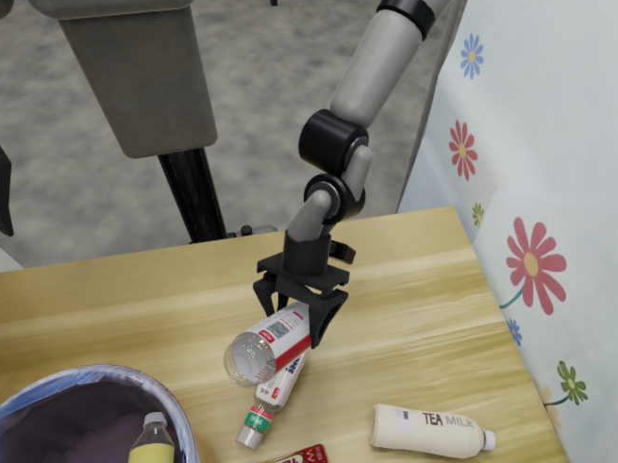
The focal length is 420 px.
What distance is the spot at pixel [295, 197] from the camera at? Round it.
approx. 194 centimetres
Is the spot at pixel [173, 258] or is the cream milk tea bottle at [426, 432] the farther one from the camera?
the spot at pixel [173, 258]
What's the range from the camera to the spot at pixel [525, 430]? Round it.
approx. 73 centimetres
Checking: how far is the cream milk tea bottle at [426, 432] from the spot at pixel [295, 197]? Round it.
approx. 137 centimetres
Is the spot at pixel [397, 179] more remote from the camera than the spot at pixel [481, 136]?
yes
